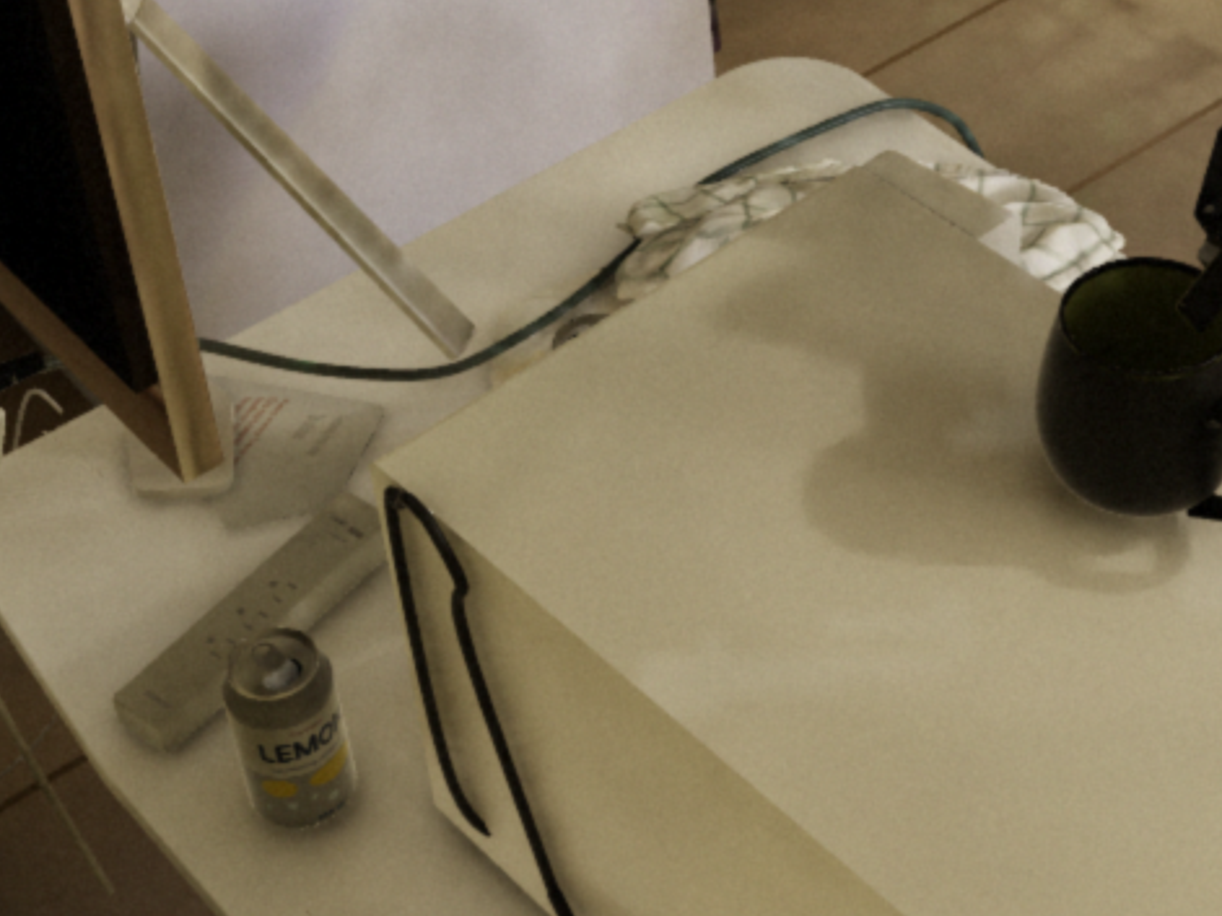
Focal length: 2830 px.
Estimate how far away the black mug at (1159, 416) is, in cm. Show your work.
True size ≈ 12.8 cm
Opposite edges: (1159, 257), (1159, 516)
Size in pixels = 516 − 257 = 259 px
Distance from the camera = focal length × true size / size in pixels = 2830 × 12.8 / 259 = 139.9 cm
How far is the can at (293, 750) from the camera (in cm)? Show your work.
True size ≈ 12.6 cm
Opposite edges: (263, 628), (312, 824)
Size in pixels = √((312 − 263)² + (824 − 628)²) = 202 px
Distance from the camera = focal length × true size / size in pixels = 2830 × 12.6 / 202 = 176.5 cm
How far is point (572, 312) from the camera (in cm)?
202.8
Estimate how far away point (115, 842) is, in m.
2.66
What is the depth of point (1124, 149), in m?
3.30
